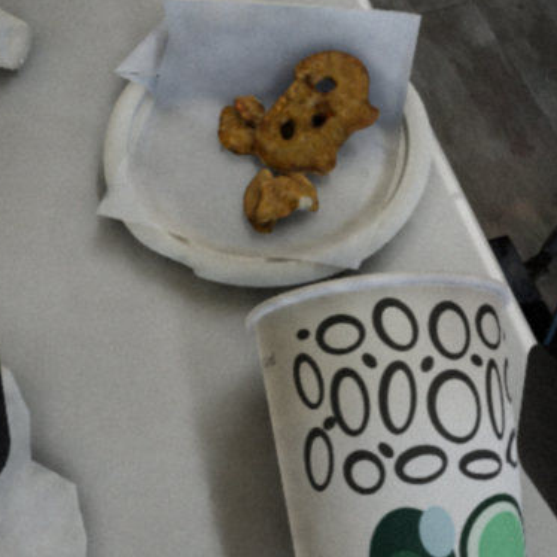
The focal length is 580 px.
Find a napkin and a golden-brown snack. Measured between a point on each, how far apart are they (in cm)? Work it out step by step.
Napkin: pixel (185, 145), depth ~ 27.8 cm
Golden-brown snack: pixel (350, 109), depth ~ 26.1 cm
Offset across the image ~ 7.8 cm
Depth offset = 27.8 - 26.1 = 1.7 cm
Distance = sqrt(offset across the image**2 + depth offset**2) = sqrt(7.8**2 + 1.7**2) = 8.0 cm
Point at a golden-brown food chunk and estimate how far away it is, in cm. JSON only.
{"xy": [253, 197], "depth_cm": 26.0}
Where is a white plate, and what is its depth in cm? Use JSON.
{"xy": [239, 264], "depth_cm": 24.1}
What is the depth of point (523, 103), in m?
1.374
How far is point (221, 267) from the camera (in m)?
0.240
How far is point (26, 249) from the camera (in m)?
0.264
